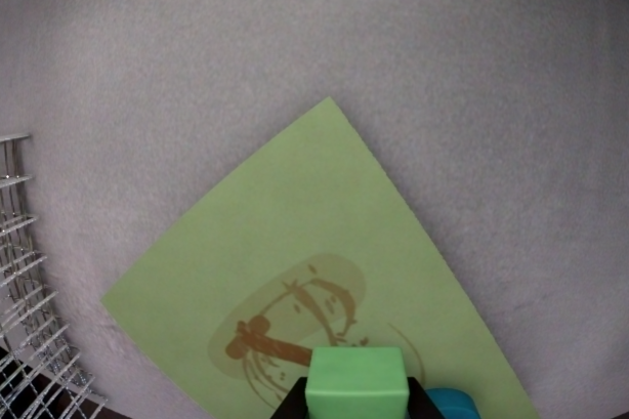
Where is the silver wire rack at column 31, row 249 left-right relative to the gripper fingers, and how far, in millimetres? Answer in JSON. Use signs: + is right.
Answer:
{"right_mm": -245}
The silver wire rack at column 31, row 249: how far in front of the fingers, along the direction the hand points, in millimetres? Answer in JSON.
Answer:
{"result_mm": 67}
